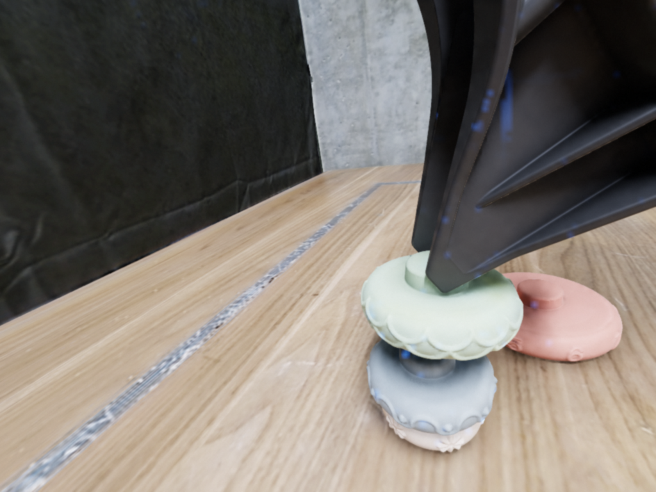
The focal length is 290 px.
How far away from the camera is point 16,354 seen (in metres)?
0.274

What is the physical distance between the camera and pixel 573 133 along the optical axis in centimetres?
8.4

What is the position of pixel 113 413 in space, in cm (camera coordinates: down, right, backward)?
(11.0, -14.1, -19.3)

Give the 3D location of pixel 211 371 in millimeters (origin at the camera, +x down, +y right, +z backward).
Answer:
(91, -85, -214)

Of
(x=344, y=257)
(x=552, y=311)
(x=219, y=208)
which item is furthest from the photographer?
(x=219, y=208)

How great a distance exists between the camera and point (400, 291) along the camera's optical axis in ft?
0.411

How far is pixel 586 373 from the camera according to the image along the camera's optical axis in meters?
0.166

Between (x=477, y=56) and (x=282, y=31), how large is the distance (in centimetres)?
80.8

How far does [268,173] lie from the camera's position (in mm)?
727

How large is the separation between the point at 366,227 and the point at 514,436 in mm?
317

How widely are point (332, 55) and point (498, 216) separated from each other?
0.910m

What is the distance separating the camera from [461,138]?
0.292ft

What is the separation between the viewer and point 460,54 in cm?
10.9

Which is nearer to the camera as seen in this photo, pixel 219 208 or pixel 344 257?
pixel 344 257

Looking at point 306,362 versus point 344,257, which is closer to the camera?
point 306,362

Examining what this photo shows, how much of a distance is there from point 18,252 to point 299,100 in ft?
2.208

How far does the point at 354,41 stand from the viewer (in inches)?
31.29

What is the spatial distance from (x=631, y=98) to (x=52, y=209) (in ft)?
1.680

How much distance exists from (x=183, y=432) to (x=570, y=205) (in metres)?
0.217

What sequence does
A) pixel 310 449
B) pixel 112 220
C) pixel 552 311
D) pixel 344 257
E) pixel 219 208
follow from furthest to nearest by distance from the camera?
1. pixel 219 208
2. pixel 112 220
3. pixel 344 257
4. pixel 552 311
5. pixel 310 449

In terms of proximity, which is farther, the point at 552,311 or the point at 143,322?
the point at 143,322

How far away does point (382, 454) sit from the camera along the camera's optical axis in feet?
0.472

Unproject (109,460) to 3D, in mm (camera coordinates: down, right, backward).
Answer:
(119, -122, -164)
